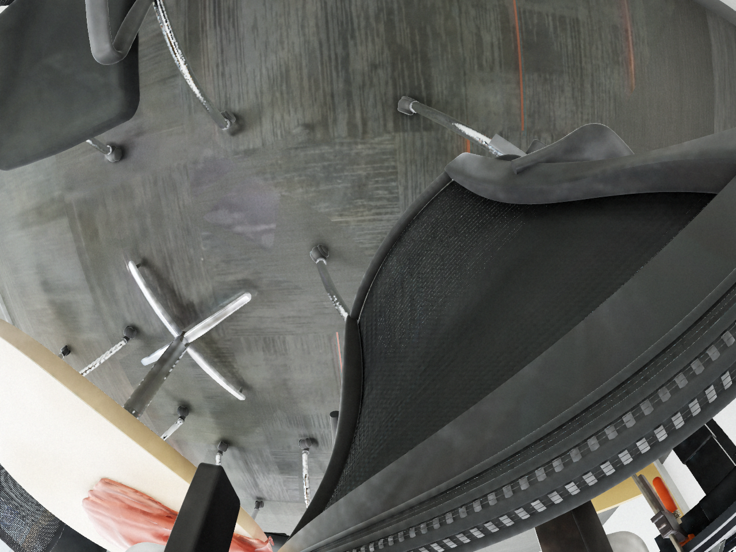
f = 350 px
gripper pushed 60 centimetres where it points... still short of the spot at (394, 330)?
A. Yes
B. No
B
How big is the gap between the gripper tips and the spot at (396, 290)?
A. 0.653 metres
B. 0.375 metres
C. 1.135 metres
B
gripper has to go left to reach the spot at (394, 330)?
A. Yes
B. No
B
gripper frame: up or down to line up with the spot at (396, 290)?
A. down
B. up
A
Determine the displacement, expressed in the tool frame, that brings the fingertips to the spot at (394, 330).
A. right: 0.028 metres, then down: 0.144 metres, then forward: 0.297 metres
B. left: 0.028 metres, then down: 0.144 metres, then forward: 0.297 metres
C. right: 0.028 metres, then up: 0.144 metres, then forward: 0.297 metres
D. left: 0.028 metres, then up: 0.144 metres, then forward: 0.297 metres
A
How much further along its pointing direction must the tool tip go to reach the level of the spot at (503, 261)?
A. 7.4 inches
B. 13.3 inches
A
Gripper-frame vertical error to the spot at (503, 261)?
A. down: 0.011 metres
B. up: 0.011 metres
A
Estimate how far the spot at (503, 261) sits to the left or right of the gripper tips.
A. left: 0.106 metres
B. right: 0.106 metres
B
